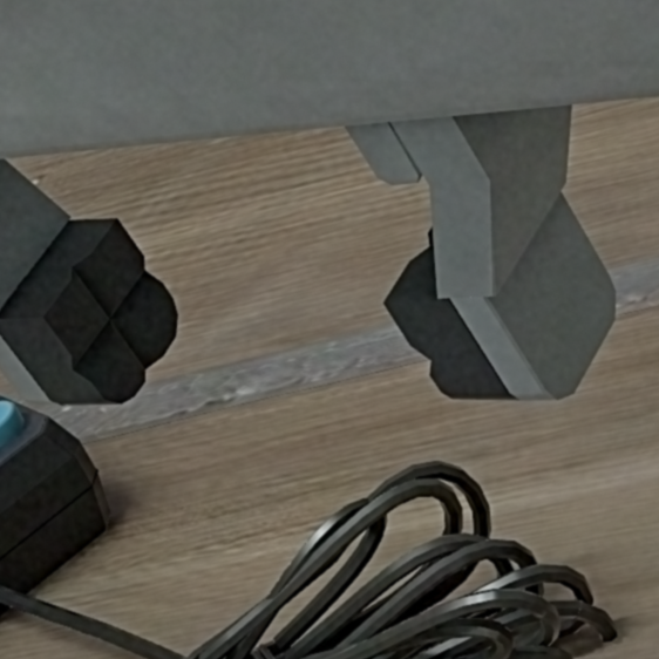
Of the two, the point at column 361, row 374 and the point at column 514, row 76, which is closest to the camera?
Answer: point at column 514, row 76
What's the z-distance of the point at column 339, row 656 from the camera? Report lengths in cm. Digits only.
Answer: 56.8
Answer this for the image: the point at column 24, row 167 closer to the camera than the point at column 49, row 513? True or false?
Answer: False.
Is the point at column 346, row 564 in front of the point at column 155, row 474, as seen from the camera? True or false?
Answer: True.
